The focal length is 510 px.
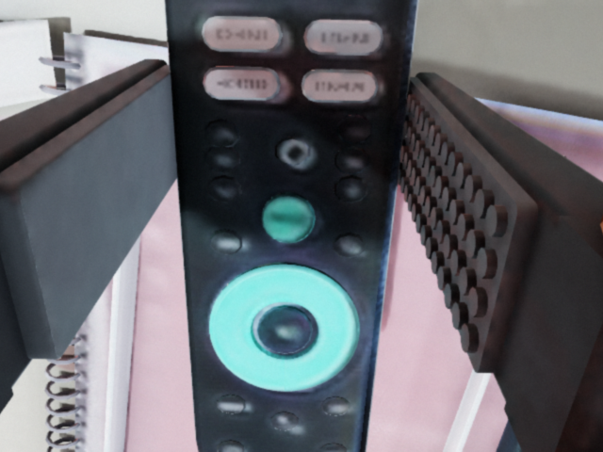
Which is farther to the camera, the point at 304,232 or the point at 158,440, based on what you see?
the point at 158,440

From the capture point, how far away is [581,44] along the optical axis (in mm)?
161

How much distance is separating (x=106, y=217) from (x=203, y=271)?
0.044 m

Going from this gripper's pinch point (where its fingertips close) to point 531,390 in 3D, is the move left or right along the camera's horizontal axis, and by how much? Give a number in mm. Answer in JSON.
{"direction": "right", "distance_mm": 23}

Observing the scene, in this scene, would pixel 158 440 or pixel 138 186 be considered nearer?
pixel 138 186

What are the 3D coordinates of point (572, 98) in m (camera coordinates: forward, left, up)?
(0.167, -0.090, 0.042)

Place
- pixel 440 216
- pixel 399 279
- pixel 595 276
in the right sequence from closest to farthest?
pixel 595 276 < pixel 440 216 < pixel 399 279

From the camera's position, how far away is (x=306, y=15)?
89mm

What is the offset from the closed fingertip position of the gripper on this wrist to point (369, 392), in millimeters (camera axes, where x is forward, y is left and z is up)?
(13, -18, -62)

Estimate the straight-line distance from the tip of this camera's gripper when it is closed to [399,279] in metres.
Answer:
0.093

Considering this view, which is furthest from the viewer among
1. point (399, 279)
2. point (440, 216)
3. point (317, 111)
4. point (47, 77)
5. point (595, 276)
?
point (399, 279)

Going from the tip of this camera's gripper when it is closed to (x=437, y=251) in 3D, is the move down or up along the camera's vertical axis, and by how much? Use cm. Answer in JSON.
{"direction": "down", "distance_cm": 2.6}

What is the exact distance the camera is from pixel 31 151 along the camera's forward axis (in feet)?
0.176

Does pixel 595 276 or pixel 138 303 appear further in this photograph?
pixel 138 303

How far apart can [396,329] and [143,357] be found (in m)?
0.096

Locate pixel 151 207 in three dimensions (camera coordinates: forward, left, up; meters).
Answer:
(0.085, 0.025, 0.003)

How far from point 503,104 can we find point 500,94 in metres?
0.011

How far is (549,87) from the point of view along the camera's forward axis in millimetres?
166

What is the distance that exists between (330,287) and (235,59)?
4.9 cm

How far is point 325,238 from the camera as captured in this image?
0.105m

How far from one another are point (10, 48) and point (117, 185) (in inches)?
4.56

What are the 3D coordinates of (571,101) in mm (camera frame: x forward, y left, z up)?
(168, -90, 41)

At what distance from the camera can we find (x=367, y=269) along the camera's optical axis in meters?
0.108

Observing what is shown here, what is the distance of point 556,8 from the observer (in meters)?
0.157

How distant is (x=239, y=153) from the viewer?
99mm

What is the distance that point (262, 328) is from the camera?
0.113 m
